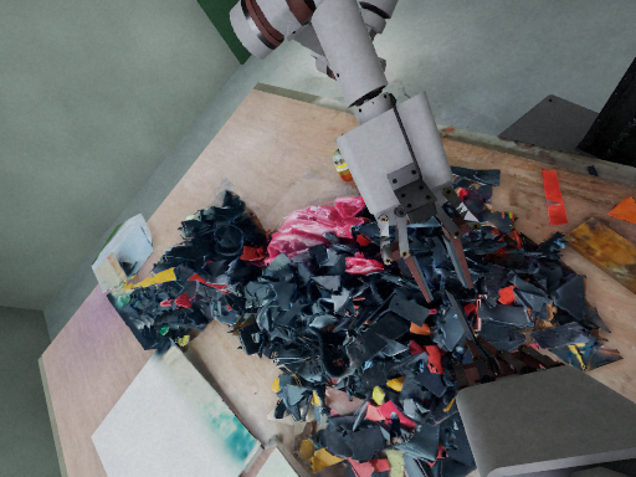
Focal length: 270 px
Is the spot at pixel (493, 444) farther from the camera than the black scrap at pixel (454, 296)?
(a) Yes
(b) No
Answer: (b) No
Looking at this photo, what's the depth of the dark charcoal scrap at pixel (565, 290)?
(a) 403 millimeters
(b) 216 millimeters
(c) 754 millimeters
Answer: (a) 403 millimeters
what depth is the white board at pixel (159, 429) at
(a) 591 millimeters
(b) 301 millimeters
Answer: (a) 591 millimeters
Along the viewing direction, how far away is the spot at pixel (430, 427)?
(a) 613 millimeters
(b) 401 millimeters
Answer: (b) 401 millimeters
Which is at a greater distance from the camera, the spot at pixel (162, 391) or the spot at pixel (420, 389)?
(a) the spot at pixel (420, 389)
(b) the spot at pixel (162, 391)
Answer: (b) the spot at pixel (162, 391)
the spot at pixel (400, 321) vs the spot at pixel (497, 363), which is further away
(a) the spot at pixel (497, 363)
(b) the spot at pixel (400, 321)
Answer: (b) the spot at pixel (400, 321)
